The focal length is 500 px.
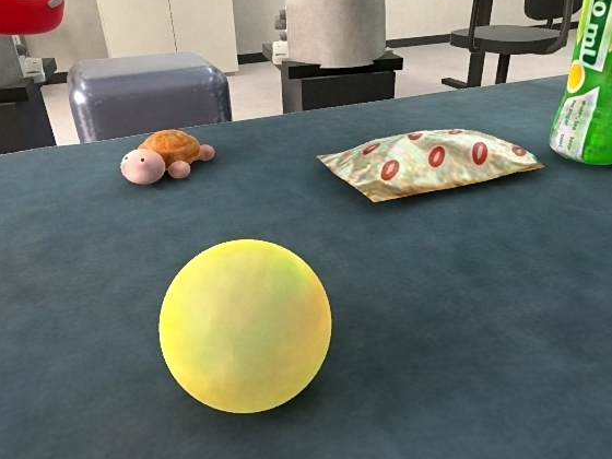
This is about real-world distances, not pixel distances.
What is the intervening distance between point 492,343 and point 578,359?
0.115ft

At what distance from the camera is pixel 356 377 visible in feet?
0.67

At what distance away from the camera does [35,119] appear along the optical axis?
68.6 centimetres

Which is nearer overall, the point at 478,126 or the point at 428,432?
the point at 428,432

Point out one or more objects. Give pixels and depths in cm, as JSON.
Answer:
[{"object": "yellow ball", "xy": [251, 322], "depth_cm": 15.7}, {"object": "toy turtle", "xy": [188, 150], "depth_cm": 39.6}, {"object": "snack bag", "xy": [398, 176], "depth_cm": 34.4}]

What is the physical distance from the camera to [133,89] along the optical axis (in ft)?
2.10

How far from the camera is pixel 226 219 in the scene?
0.33m

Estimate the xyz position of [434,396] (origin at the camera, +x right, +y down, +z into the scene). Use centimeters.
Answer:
(5.1, 6.6, 19.4)

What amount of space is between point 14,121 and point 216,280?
0.58 m

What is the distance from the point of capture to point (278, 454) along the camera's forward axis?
17.4cm

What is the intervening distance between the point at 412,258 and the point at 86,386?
176 mm

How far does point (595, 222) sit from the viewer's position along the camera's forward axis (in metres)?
0.31

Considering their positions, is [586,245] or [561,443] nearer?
[561,443]

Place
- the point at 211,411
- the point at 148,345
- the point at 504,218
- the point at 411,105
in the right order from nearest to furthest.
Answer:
the point at 211,411 < the point at 148,345 < the point at 504,218 < the point at 411,105

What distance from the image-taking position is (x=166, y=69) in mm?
669

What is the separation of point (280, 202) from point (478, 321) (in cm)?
16.5

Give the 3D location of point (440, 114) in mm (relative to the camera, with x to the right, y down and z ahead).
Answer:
(142, -122, 521)

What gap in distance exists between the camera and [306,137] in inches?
18.44
